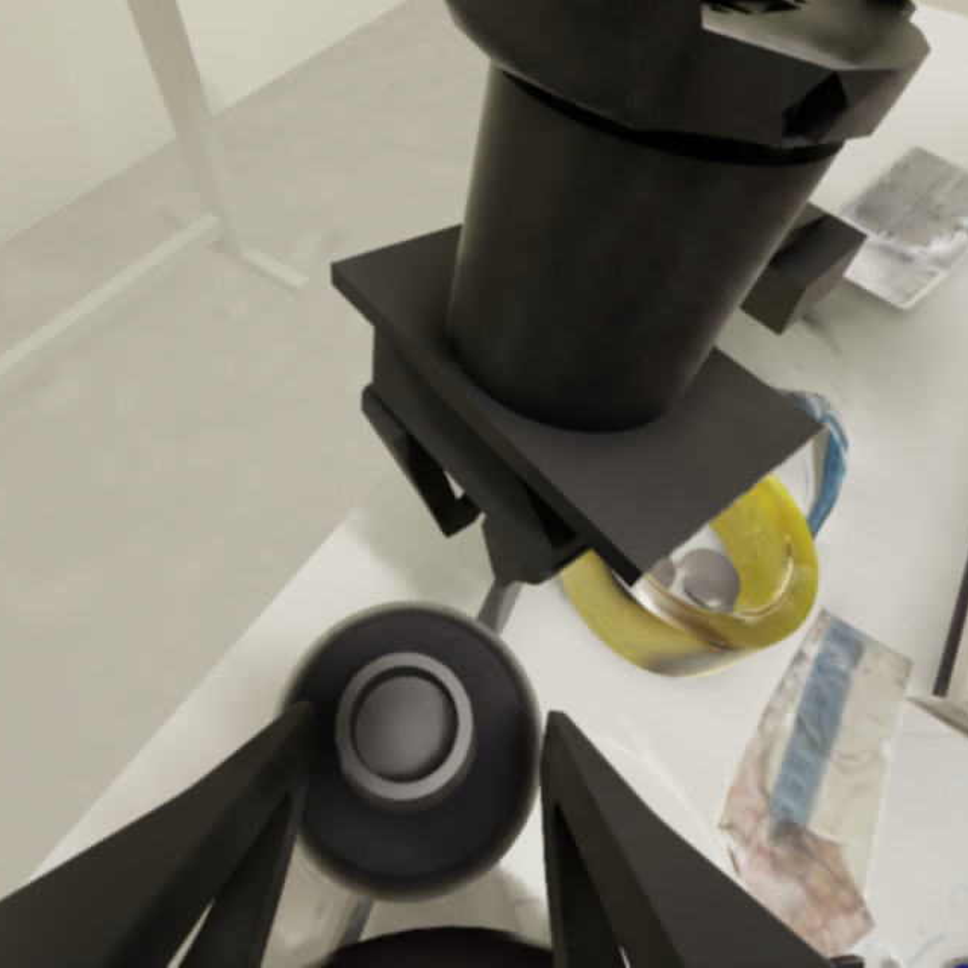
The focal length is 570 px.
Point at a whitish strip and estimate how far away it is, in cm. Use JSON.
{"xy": [803, 843], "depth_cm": 21.2}
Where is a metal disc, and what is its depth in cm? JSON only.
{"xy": [705, 576], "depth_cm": 26.0}
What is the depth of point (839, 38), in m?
0.073
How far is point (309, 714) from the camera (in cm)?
10.3
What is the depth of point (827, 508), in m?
0.283
